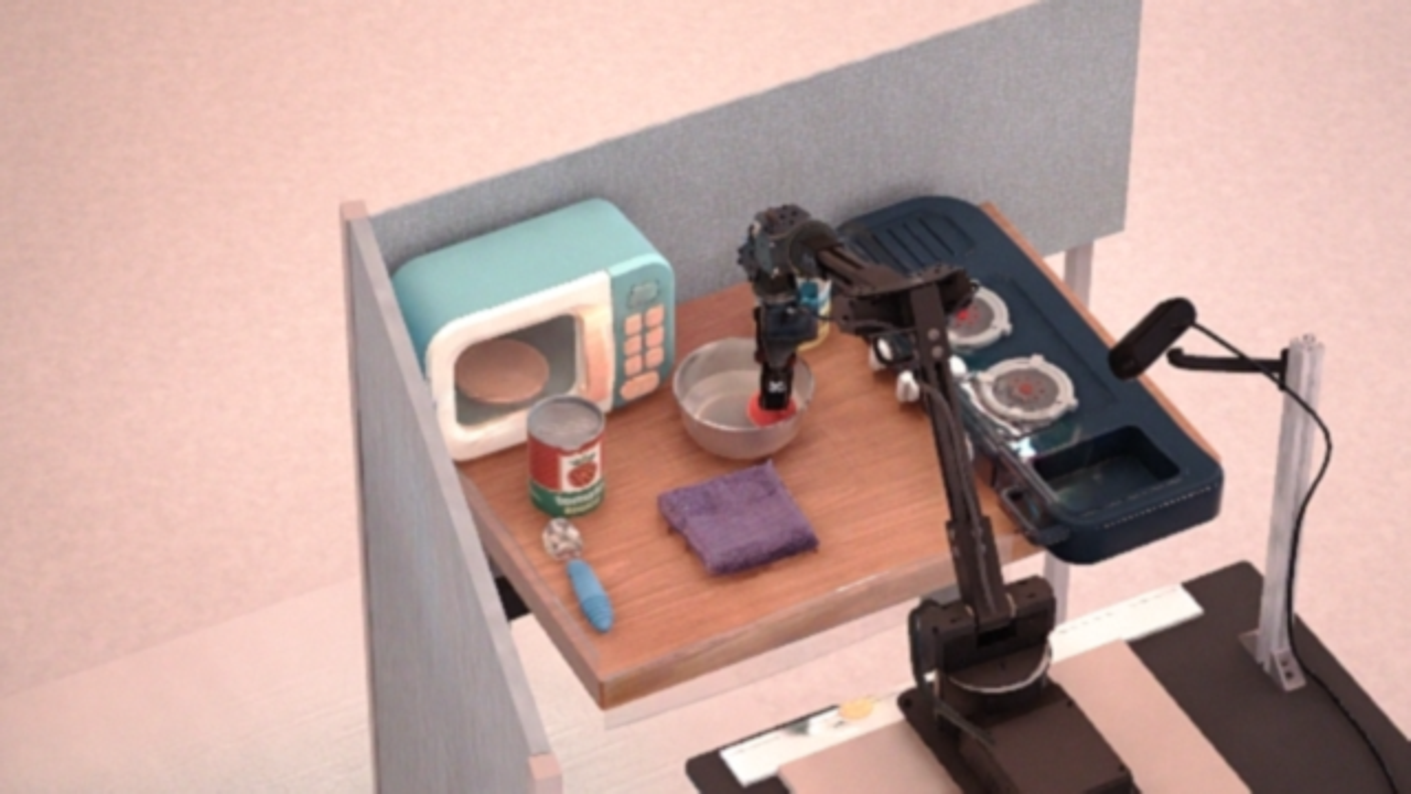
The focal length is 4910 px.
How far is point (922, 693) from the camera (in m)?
3.847
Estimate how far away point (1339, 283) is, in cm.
549.4
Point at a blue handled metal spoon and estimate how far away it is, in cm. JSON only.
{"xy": [556, 537], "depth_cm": 411.1}
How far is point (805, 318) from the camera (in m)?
4.126
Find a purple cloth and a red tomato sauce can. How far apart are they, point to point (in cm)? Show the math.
Purple cloth: pixel (746, 501), depth ≈ 412.3 cm
Red tomato sauce can: pixel (578, 473), depth ≈ 410.2 cm
Difference in the image plane ≈ 14.2 cm
Depth difference = 412.3 − 410.2 = 2.1 cm
Distance = √(difference in the image plane² + depth difference²) = √(14.2² + 2.1²) = 14.4 cm
